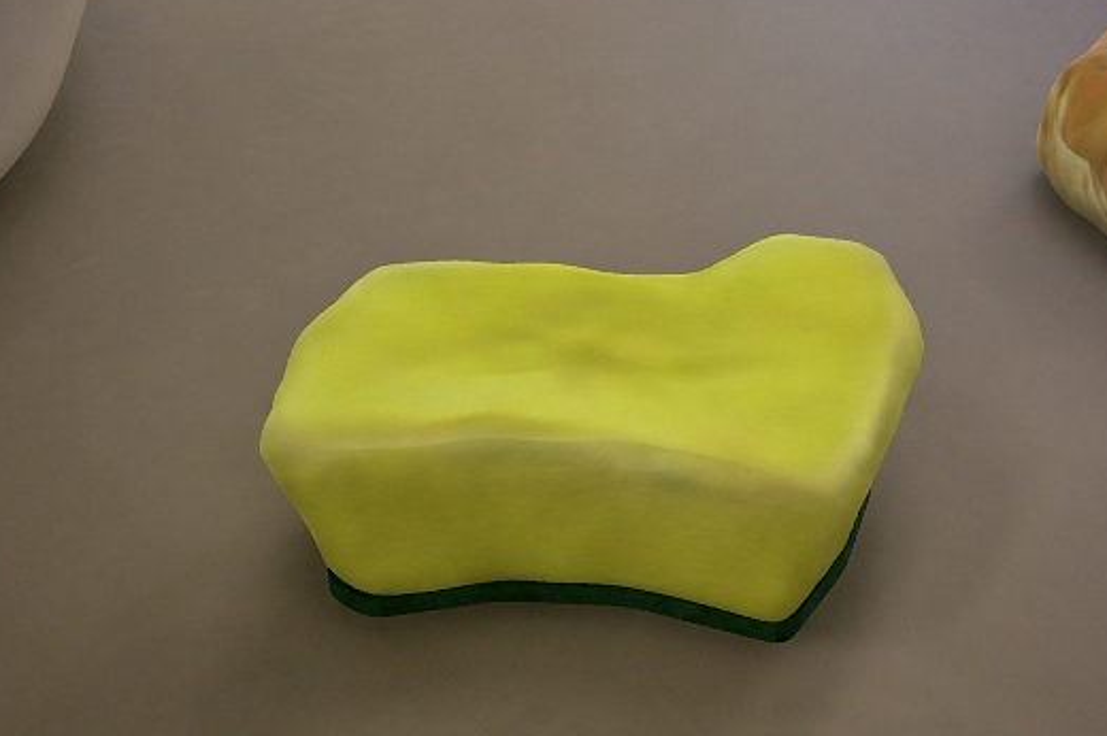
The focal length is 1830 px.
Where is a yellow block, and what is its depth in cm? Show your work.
Location: (469, 398)
Edges: (272, 405), (887, 445)
Apparent size = √((887 − 272)² + (445 − 405)²) = 616 px
Actual size ≈ 7.2 cm
Depth = focal length × actual size ÷ apparent size = 1830 × 7.2 ÷ 616 = 21.4 cm
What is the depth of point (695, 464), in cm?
20.5
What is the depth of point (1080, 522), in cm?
23.5
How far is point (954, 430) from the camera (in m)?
0.253
